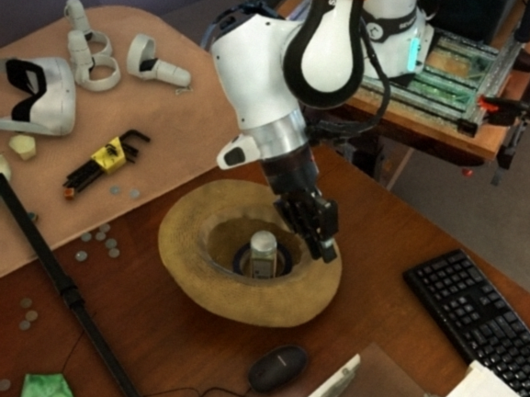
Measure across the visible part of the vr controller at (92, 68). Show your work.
True span ≈ 11.3 cm
Edge pixels: (70, 50), (113, 85)
Apparent span = sqrt((113 - 70)^2 + (85 - 50)^2) = 55 px
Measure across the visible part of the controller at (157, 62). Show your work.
True span ≈ 13.8 cm
Edge pixels: (129, 50), (190, 77)
Apparent span = sqrt((190 - 129)^2 + (77 - 50)^2) = 67 px
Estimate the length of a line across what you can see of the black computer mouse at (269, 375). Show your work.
True span ≈ 5.8 cm
Edge pixels: (260, 358), (277, 389)
Apparent span = sqrt((277 - 260)^2 + (389 - 358)^2) = 35 px
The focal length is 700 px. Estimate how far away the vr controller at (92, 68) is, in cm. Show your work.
Distance = focal length * true span / apparent span = 700 * 11.3 / 55 = 143.8 cm
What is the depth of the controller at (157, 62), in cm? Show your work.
Distance = focal length * true span / apparent span = 700 * 13.8 / 67 = 144.2 cm
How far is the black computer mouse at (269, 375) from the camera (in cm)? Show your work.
Distance = focal length * true span / apparent span = 700 * 5.8 / 35 = 116.0 cm
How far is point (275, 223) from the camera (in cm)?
128.5
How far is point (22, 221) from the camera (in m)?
1.273
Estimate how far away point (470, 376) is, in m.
0.978
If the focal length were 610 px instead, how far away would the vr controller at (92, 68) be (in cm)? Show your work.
Distance = focal length * true span / apparent span = 610 * 11.3 / 55 = 125.3 cm
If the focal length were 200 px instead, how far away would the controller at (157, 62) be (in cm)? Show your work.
Distance = focal length * true span / apparent span = 200 * 13.8 / 67 = 41.2 cm
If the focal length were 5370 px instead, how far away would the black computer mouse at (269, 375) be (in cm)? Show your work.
Distance = focal length * true span / apparent span = 5370 * 5.8 / 35 = 889.9 cm
